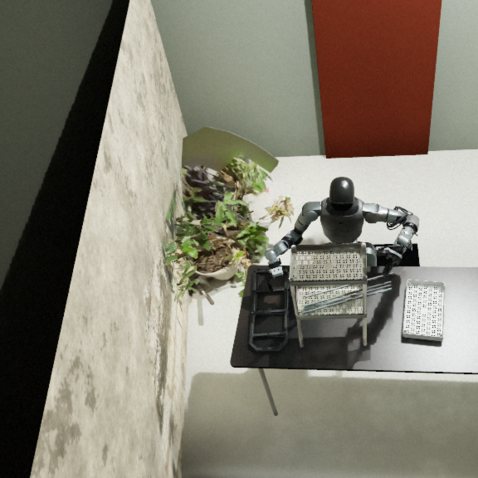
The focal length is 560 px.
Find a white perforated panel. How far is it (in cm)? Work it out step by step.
Position in the image: (439, 285)
Edges: (405, 308), (444, 312)
Span in the image = √((444 − 405)² + (312 − 308)²) = 39 px
Physical span ≈ 18.2 cm
Depth = focal length × physical span ÷ span in the image = 560 × 18.2 ÷ 39 = 261.3 cm
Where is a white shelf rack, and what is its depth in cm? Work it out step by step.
Position in the image: (305, 284)
Edges: (292, 296), (366, 294)
Span in the image = √((366 − 292)² + (296 − 294)²) = 74 px
Physical span ≈ 29.7 cm
Depth = focal length × physical span ÷ span in the image = 560 × 29.7 ÷ 74 = 224.8 cm
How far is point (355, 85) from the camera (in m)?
3.923
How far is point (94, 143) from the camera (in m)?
3.023
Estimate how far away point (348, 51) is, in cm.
371.8
